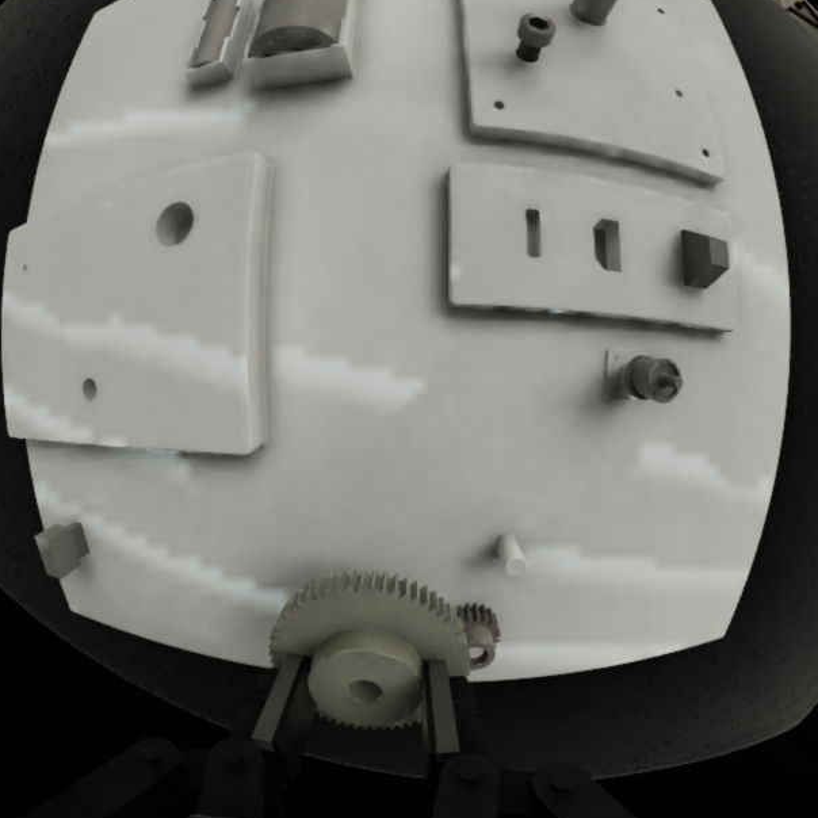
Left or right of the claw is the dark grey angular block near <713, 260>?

Right

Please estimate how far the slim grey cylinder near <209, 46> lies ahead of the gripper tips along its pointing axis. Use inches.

1.0in

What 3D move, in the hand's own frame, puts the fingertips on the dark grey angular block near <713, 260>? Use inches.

4.5in to the right, 5.2in up and 0.6in forward

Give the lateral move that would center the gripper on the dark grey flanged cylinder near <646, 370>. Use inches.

3.3in to the right

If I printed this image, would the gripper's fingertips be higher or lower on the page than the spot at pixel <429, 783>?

Higher

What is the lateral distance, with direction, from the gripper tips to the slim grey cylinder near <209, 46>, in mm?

68mm to the left

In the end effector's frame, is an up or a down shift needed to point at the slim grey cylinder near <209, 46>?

Up

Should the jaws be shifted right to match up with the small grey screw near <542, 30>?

Yes

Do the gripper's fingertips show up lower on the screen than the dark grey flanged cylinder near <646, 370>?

Yes

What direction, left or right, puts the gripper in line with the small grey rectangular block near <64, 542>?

Left

